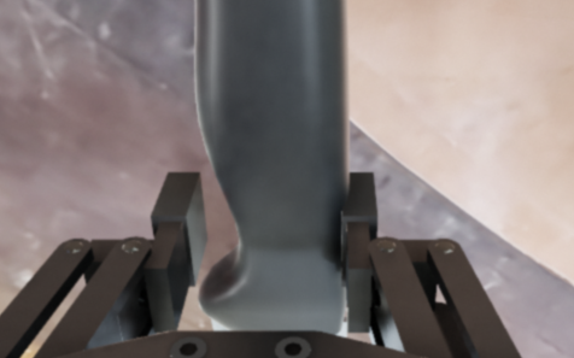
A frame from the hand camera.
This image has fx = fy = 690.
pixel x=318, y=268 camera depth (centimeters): 14
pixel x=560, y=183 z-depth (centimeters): 22
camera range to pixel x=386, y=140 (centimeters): 21
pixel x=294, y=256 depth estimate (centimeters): 14
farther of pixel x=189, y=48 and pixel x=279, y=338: pixel x=189, y=48
